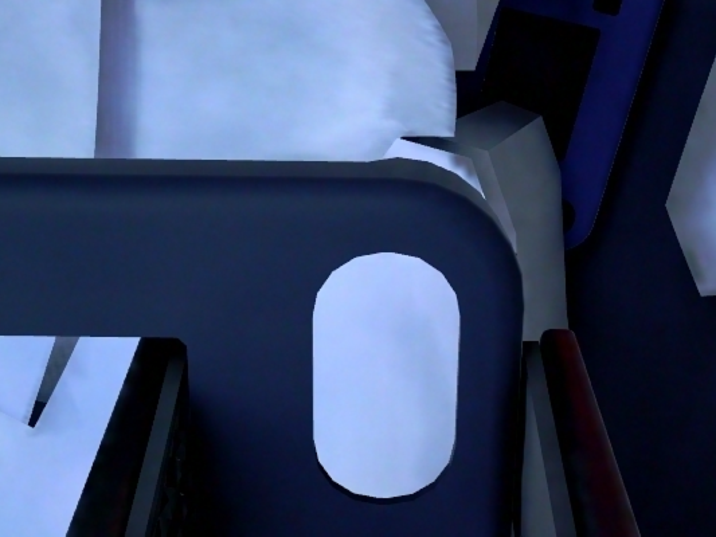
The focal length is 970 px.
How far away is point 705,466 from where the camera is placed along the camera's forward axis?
1.394ft

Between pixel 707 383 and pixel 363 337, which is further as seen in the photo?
pixel 707 383

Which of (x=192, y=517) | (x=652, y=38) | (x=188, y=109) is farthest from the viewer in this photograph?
(x=652, y=38)

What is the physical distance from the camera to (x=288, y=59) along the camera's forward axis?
0.27 metres

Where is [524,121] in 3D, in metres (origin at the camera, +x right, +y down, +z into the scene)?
(0.059, -0.053, 0.344)

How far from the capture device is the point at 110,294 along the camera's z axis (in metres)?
0.11

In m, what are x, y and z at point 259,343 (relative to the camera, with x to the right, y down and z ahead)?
(-0.011, 0.008, 0.109)

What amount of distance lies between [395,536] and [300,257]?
0.04m

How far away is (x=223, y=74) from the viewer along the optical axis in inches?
11.00

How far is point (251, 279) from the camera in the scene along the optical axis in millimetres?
107

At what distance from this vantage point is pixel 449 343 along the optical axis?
311 mm

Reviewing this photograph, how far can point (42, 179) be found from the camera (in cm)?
10.7

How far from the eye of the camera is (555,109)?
0.37m

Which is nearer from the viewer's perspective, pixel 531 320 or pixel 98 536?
pixel 98 536

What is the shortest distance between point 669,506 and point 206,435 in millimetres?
374

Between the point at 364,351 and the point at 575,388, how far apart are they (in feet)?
0.69
